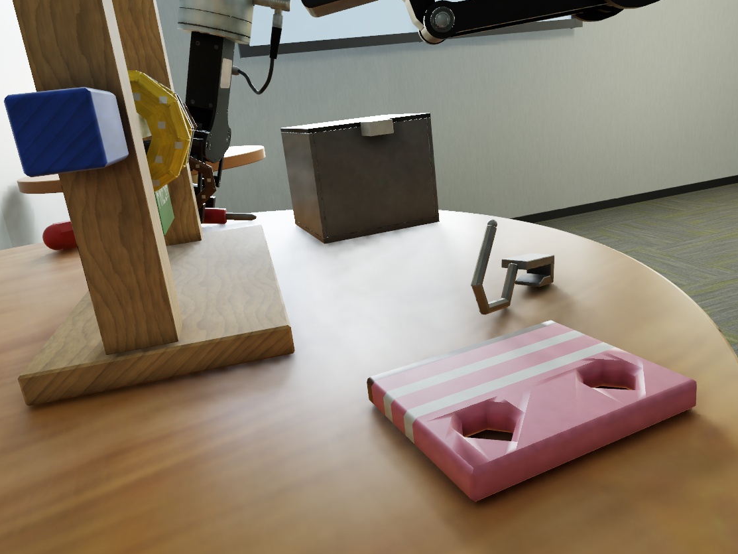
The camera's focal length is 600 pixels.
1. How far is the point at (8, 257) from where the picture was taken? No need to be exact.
50 cm
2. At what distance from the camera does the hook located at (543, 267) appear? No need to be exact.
27 cm
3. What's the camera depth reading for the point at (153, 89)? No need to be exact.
25 cm
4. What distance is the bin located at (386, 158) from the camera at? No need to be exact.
41 cm
